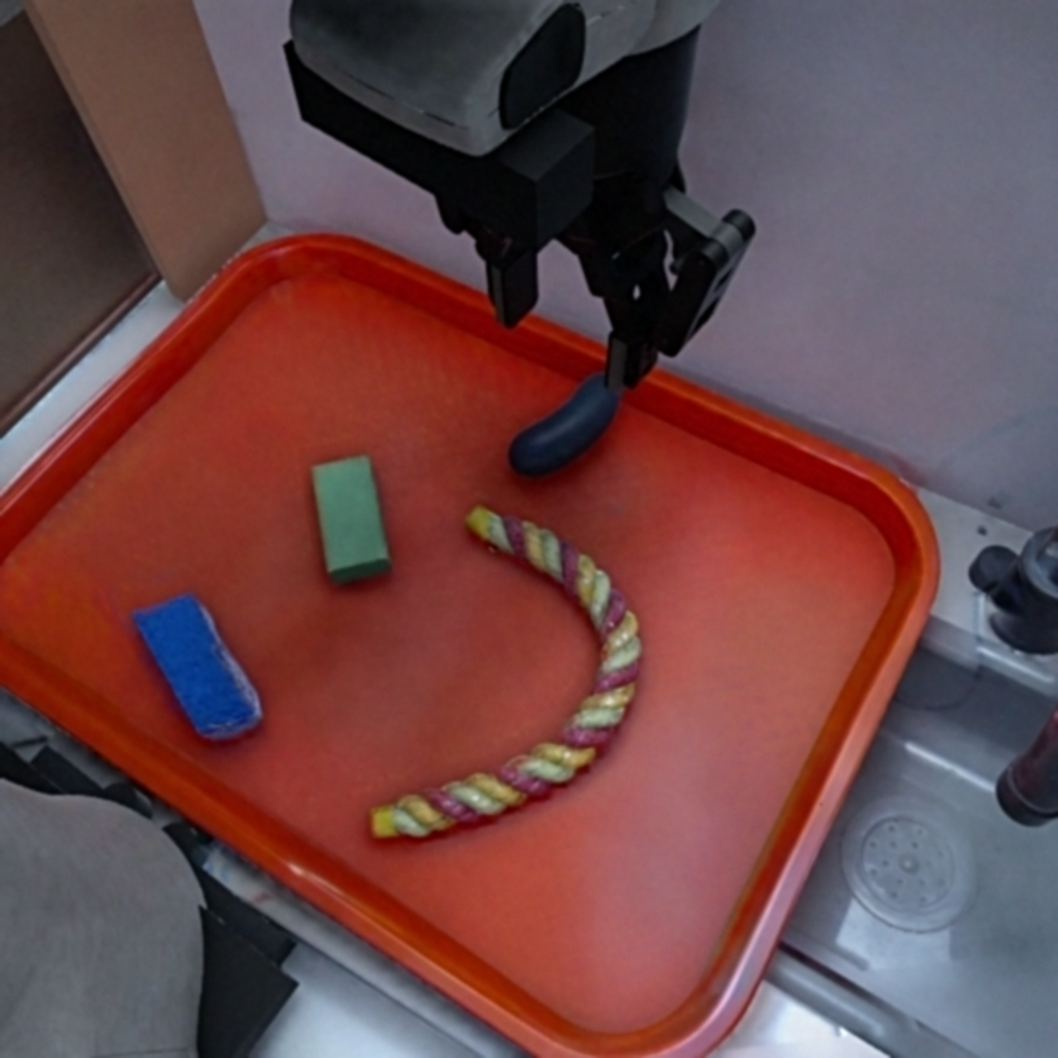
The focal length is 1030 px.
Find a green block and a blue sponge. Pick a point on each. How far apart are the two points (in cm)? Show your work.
Green block: at (359, 519), depth ≈ 48.8 cm
Blue sponge: at (181, 657), depth ≈ 45.6 cm
Offset across the image ≈ 9.6 cm
Depth offset = 48.8 - 45.6 = 3.2 cm
Straight-line distance = √(offset across the image² + depth offset²) = √(9.6² + 3.2²) = 10.1 cm
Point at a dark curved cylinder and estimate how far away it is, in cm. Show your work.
Pixel: (567, 428)
Opposite edges: (552, 413), (584, 452)
Apparent size = √((584 - 552)² + (452 - 413)²) = 50 px
Actual size ≈ 2.5 cm
Distance = focal length · actual size / apparent size = 1030 · 2.5 / 50 = 51.5 cm
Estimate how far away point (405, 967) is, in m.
0.39
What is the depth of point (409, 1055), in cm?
39.7
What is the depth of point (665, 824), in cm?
42.5
